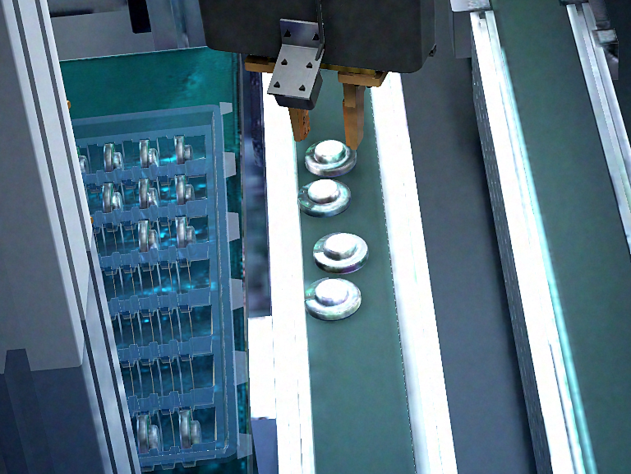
**Question:** i need the depth for the silver stepped disc at (193, 430)
Use cm. Tell me briefly.
**Answer:** Looks like 112.9cm.

**Question:** The spot at pixel (288, 48) — depth (cm)? Tell me briefly.
**Answer:** Roughly 113.9cm from the viewpoint.

**Question:** For this image, is the spot at pixel (320, 30) less than 200cm away from the camera? Yes or no?
**Answer:** yes

**Question:** If I'm looking through this camera, how far away is the spot at pixel (316, 252) (cm)? Tell me briefly.
**Answer:** Depth: 113.9cm.

**Question:** Let me check the distance from the spot at pixel (142, 439) to the silver stepped disc at (193, 430). Use cm. Tell me briefly.
**Answer:** Estimated: 3.1cm.

**Question:** Distance, the spot at pixel (288, 48) to the spot at pixel (316, 252) (cm)? Tell me briefly.
**Answer:** Looks like 12.3cm.

**Question:** Now find how far the spot at pixel (336, 256) is from the spot at pixel (320, 30). Use cm. Tell me briefly.
**Answer:** Close to 13.4cm.

